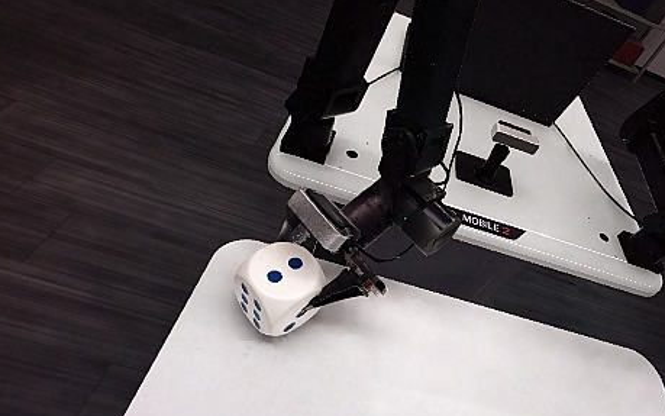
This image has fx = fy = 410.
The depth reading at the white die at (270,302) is 45.9 cm.
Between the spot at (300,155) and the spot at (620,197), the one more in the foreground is the spot at (300,155).
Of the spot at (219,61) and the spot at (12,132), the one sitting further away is the spot at (219,61).
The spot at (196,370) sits 47.8 cm from the camera.
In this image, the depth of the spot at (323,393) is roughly 48.1 cm.
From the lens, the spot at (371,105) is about 78.8 cm away.
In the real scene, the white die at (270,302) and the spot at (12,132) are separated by 150.8 cm, point to point.
